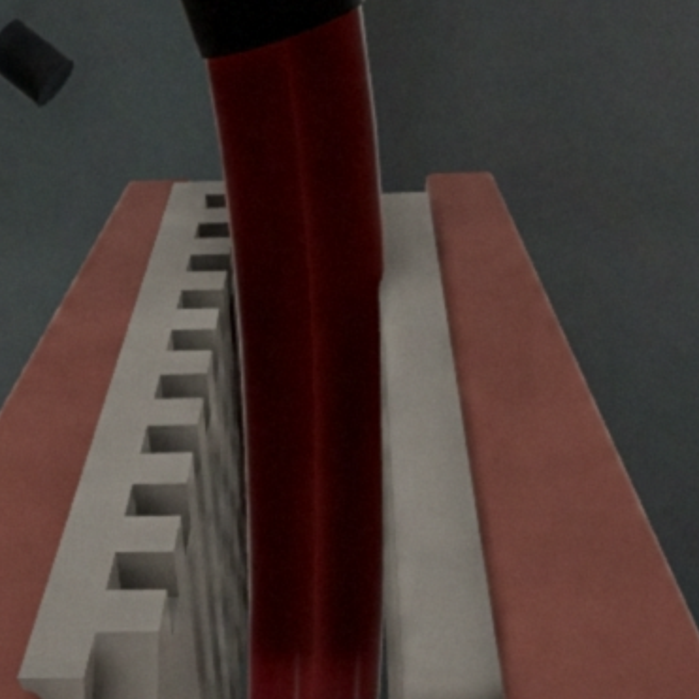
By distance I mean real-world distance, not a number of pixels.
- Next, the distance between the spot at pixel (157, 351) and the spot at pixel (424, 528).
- roughly 16 mm
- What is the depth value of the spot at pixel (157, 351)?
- About 55 mm from the camera.
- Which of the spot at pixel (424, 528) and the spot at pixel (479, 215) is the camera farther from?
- The spot at pixel (479, 215) sits farther back.
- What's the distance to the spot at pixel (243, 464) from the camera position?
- Somewhere near 70 mm.
